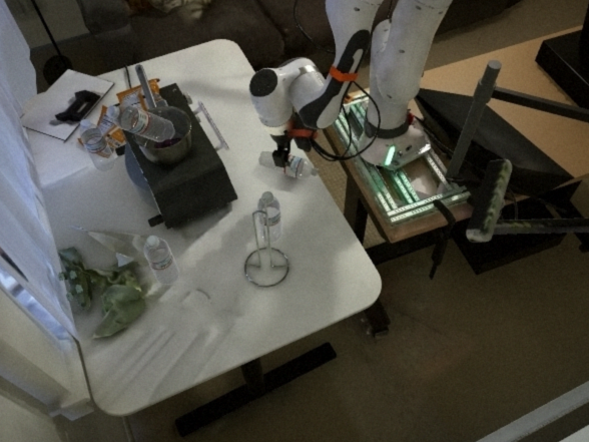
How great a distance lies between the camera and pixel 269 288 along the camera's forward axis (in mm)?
1444

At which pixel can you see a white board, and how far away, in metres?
(58, 91), 1.862 metres

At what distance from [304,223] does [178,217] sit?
1.181ft

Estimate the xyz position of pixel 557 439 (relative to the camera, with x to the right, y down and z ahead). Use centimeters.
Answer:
(94.7, 78.6, 189.7)

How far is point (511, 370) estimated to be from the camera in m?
2.035

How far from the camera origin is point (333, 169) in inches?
101.90

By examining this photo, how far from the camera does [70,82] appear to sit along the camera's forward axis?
1886mm

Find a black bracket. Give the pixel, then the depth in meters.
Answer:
[73, 112], 1.776 meters

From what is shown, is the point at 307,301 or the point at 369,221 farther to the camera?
the point at 369,221

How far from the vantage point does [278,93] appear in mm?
1210

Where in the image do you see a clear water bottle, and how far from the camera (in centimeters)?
(96,152), 158.8 centimeters

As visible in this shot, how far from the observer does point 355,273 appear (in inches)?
57.70

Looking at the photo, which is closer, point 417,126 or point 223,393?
point 417,126

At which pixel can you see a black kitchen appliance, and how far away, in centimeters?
(182,189), 142.1 centimeters

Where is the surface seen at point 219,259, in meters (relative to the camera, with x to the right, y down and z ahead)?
(-0.210, 0.107, 1.496)

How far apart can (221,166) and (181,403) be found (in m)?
1.044

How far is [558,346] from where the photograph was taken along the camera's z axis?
208.2cm

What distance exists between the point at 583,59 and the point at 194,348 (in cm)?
156.0

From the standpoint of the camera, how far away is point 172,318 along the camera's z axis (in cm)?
140.1

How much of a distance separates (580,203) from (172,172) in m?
1.952

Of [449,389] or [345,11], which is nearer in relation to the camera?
[345,11]
